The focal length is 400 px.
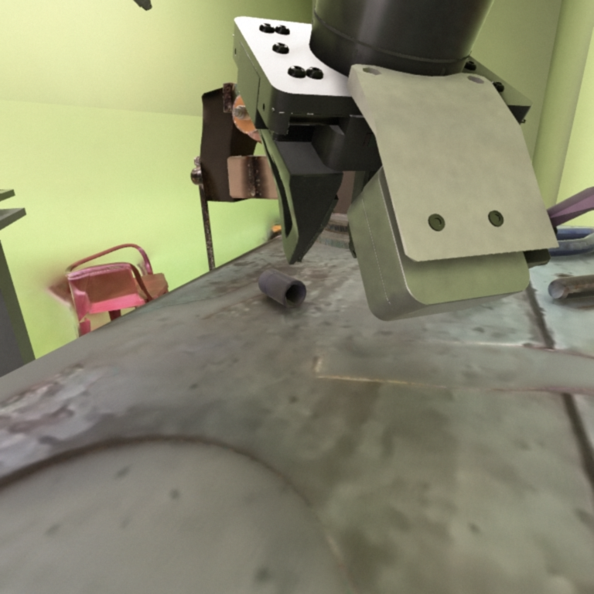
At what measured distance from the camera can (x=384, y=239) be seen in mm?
107

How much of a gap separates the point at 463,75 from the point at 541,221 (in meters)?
0.06

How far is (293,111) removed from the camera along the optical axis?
0.393 feet

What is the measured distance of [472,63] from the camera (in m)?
0.16

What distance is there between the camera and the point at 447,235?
4.10 inches

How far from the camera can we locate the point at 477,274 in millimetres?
108

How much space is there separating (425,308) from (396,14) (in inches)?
3.38

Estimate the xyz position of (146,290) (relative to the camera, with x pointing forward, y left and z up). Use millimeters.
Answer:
(1970, 749, 33)

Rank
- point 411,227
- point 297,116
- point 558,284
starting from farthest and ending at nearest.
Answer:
point 558,284 → point 297,116 → point 411,227

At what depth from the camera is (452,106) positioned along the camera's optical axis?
121 mm

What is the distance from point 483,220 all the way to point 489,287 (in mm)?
18

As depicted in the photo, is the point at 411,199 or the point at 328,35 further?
the point at 328,35

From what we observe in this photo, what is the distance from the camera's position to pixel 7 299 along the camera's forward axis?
0.59m

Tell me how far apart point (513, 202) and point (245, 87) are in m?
0.10

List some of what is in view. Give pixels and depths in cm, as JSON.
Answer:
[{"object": "dark socket", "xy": [288, 285], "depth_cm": 25.2}]

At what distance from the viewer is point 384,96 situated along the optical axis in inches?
4.53

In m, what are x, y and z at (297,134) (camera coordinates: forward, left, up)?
(0.148, 0.000, 0.061)

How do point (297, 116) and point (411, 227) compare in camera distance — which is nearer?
point (411, 227)
